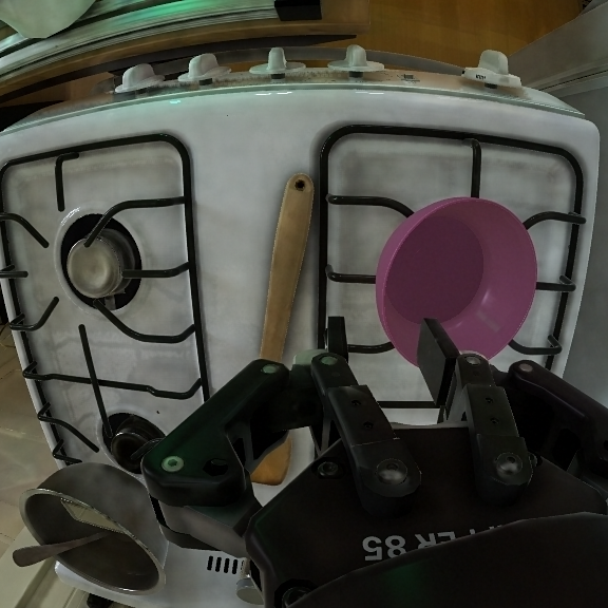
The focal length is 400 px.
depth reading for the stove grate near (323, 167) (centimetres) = 29.1
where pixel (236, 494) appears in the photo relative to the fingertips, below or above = below
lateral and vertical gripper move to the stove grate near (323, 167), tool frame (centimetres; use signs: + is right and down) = -2.4, -6.9
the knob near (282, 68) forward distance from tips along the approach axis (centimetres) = 19.5
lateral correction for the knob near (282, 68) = left
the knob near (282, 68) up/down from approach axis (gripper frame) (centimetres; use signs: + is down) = -15.8
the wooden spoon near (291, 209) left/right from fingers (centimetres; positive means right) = -4.7
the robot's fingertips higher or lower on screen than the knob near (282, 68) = lower
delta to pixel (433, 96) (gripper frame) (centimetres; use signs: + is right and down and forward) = +6.2, -13.0, +15.5
